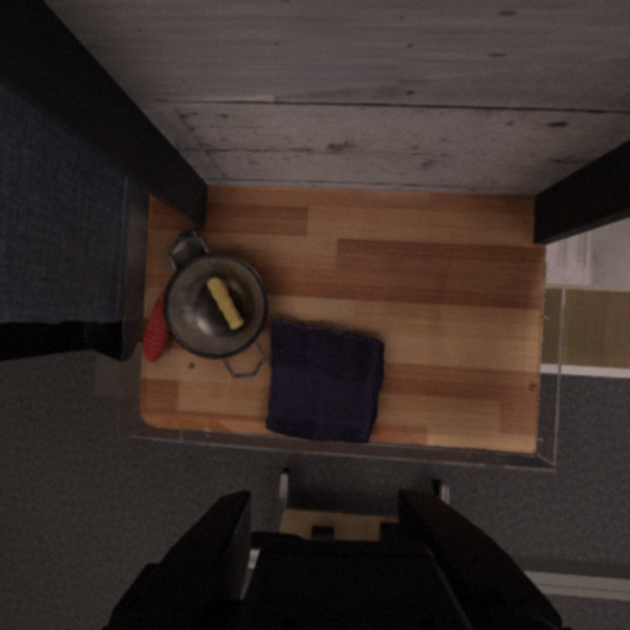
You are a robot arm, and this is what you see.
pixel <489, 347> observed depth (centimeters): 29.1
the yellow wavy stick at pixel <229, 311> depth value (centimeters): 28.7
the silver metal container at pixel <192, 332> depth (centimeters): 29.0
pixel <19, 266>-pixel <155, 212> closer to camera: pixel <19, 266>
farther object (pixel <227, 335> | pixel <91, 561>): pixel <91, 561>
the purple cloth at pixel <336, 398> camera distance (centimeters): 28.3
